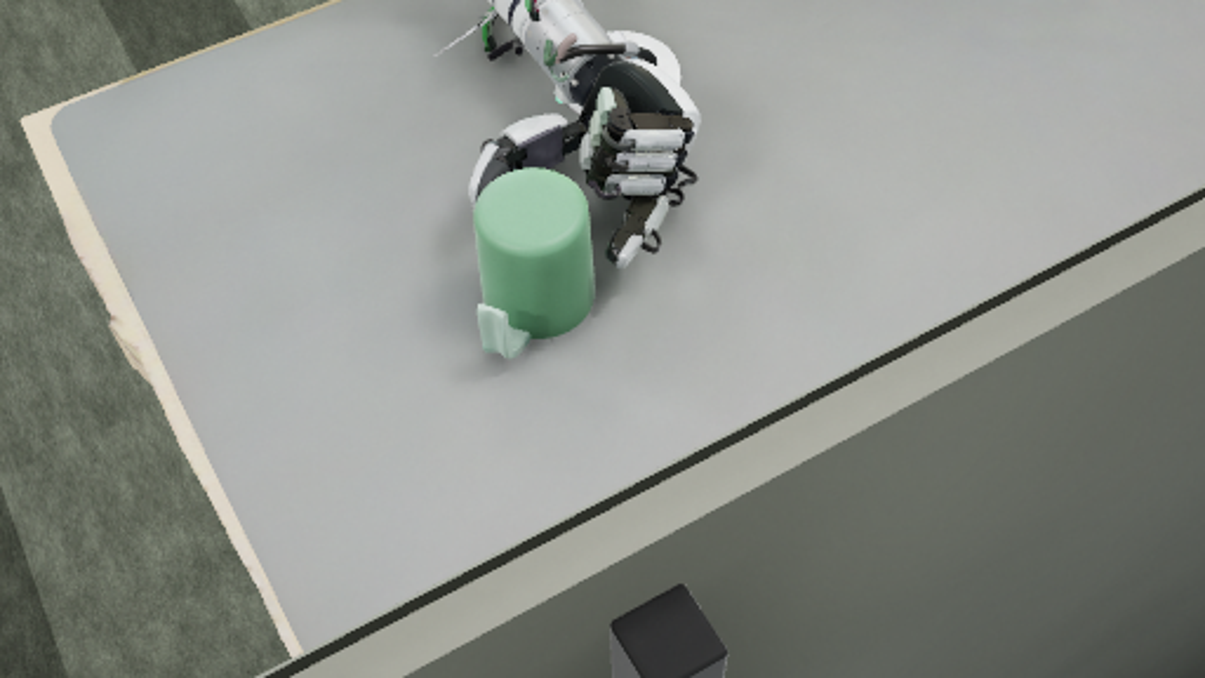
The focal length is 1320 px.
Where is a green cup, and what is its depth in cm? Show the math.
Location: (556, 286)
Endpoints: (530, 167), (538, 338)
Apparent size = sqrt((538 - 530)^2 + (338 - 167)^2) = 171 px
Physical size ≈ 12.8 cm
Distance from the camera = focal length * physical size / apparent size = 1320 * 12.8 / 171 = 98.8 cm
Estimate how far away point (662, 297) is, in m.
1.001
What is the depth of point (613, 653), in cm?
38.3
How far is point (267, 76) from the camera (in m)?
1.142
